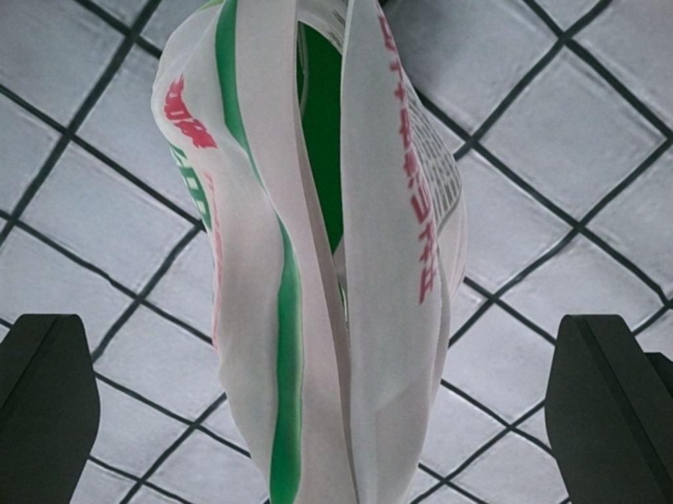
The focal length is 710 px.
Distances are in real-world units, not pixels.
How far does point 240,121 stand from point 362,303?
27 millimetres

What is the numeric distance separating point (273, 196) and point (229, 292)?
41mm

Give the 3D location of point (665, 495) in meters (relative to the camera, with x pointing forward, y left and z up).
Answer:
(0.069, -0.032, -0.023)

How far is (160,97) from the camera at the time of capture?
0.385ft

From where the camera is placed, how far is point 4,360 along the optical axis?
8.6 cm

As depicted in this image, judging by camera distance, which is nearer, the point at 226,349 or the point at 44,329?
the point at 44,329

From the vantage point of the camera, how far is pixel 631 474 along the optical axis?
0.076 meters

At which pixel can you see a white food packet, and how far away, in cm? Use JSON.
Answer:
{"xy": [273, 186], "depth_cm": 8.4}

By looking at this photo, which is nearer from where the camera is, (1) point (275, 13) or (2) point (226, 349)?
(1) point (275, 13)

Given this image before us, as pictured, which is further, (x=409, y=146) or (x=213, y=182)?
(x=213, y=182)

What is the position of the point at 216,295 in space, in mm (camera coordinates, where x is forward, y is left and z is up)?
(133, 23, -8)

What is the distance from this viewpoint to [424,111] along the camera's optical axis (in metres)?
0.144

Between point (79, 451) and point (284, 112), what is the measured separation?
57 mm

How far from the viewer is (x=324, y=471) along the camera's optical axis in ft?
0.323

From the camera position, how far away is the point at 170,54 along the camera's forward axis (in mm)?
132

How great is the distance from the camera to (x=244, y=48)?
7.9cm

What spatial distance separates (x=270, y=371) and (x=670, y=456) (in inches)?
2.27

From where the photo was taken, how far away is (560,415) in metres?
0.099
